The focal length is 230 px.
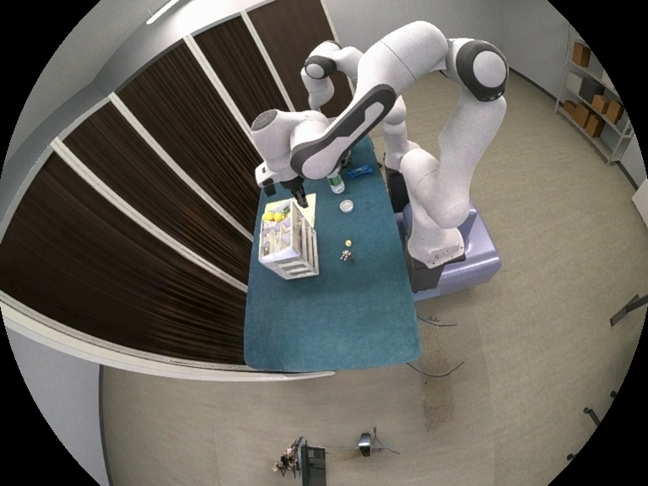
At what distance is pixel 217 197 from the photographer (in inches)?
54.50

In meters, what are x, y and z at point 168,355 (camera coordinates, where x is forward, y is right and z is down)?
(0.774, -0.706, 0.511)

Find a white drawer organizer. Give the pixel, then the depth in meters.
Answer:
(296, 264), 0.821 meters

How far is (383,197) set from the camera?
100.1cm

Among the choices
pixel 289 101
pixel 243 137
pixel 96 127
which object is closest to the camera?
pixel 96 127

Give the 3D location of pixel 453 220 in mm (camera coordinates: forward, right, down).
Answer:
(457, 294, -51)

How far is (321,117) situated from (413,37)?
0.876 feet

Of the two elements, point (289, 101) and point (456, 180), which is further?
point (289, 101)

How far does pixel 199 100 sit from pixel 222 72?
22.5 cm

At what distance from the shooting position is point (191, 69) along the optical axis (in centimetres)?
83.6

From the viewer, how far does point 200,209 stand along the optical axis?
1.22 meters

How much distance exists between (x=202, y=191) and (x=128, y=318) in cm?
91.6

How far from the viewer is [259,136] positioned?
0.43 meters

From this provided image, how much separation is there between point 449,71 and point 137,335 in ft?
4.16

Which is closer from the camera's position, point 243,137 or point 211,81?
point 211,81

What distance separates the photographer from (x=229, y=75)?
103.1 cm

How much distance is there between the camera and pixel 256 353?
81.7 centimetres

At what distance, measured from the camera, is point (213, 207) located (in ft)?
4.52
